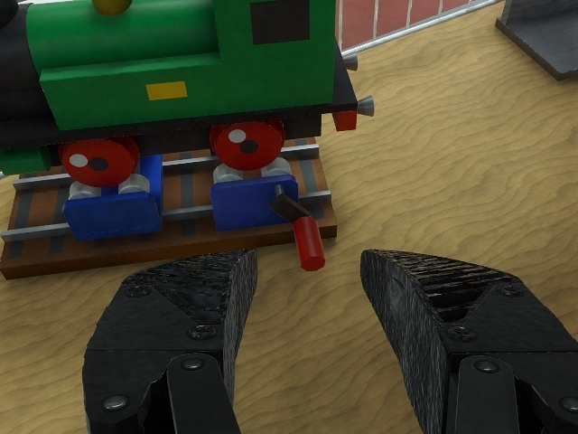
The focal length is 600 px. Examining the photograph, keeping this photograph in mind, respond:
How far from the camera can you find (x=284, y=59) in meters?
0.214

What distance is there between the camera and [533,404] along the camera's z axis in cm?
9.0

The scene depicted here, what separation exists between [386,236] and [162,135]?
0.371 feet

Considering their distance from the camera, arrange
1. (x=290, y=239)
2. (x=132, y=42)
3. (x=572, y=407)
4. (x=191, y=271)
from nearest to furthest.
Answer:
(x=572, y=407)
(x=191, y=271)
(x=132, y=42)
(x=290, y=239)

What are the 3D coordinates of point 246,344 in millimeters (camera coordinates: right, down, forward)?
(-18, 52, 246)

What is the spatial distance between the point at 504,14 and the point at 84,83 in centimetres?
28.2

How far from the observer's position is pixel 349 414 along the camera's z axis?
0.225 m

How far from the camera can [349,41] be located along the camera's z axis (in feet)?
6.721

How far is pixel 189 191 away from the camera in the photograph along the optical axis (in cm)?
29.0

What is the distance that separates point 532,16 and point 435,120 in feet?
0.389

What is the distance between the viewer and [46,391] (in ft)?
0.769

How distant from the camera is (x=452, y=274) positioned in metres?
0.136

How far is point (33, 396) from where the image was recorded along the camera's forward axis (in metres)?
0.233

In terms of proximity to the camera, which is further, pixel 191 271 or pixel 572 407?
pixel 191 271

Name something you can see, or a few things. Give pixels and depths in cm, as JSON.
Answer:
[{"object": "blue toy chassis", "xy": [109, 211], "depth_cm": 25.3}, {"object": "toy train", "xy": [233, 143], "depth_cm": 24.5}]

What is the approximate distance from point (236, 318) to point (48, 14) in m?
0.136

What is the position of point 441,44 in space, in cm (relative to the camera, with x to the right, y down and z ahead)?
(9.8, -11.1, 38.3)

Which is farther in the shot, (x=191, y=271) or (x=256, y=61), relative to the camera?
(x=256, y=61)
